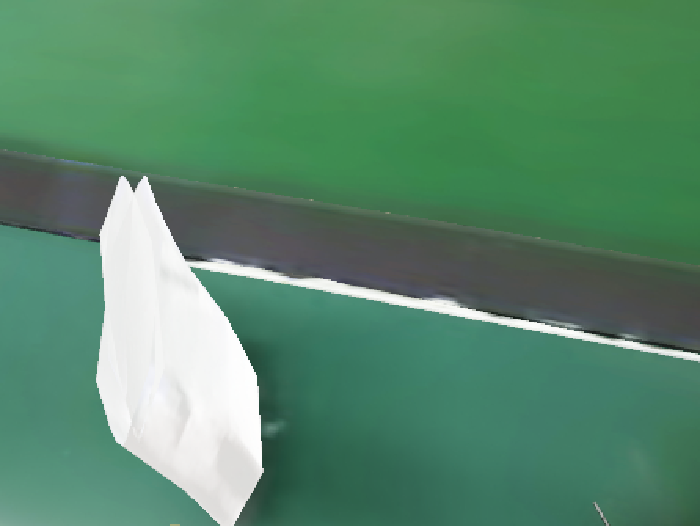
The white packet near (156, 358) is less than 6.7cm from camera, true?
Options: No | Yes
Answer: No
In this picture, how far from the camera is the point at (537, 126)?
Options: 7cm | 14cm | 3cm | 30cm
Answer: 30cm
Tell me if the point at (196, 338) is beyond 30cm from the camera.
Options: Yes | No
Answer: No
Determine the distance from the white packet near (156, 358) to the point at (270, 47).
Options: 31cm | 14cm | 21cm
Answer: 21cm
